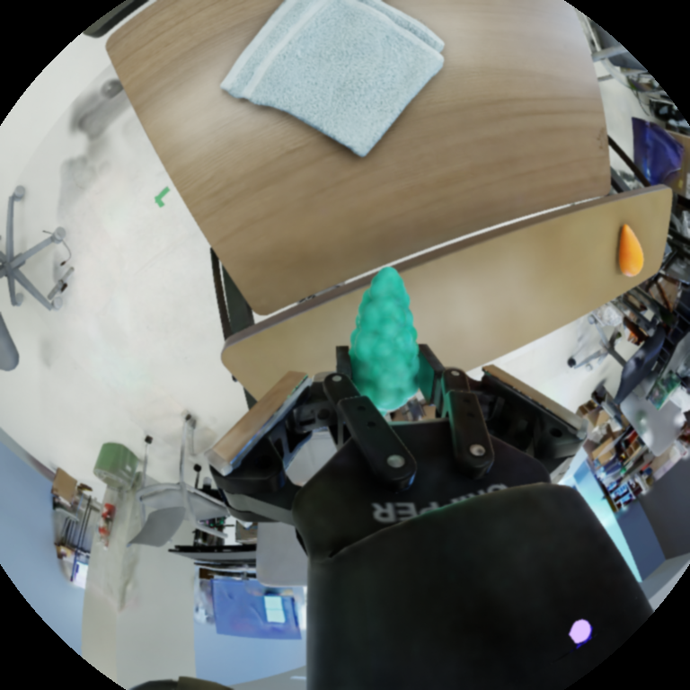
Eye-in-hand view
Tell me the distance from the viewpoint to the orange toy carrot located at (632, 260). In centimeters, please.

19 centimeters.

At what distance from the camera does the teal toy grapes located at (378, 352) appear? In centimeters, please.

14 centimeters.

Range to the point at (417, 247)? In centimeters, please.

33 centimeters.

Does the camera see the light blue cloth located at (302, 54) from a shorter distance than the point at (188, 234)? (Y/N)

Y.

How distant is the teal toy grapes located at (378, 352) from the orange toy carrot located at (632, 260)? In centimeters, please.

34 centimeters.

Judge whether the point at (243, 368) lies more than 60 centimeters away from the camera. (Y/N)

N.

